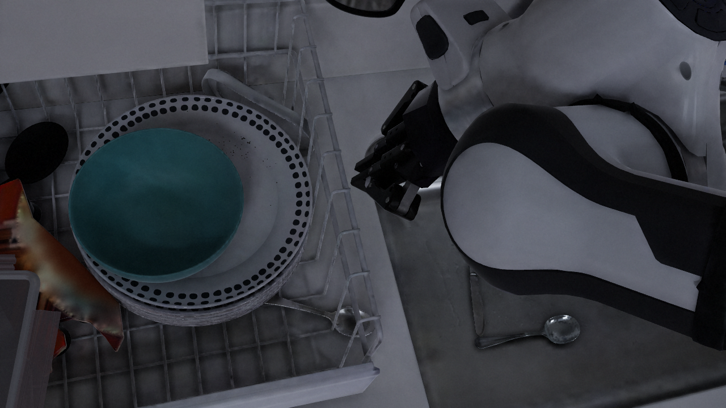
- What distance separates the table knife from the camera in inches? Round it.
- 40in
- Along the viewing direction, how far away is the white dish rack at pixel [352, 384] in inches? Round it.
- 28in
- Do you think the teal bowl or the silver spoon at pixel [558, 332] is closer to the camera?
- the teal bowl
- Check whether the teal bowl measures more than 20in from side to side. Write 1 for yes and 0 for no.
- 0
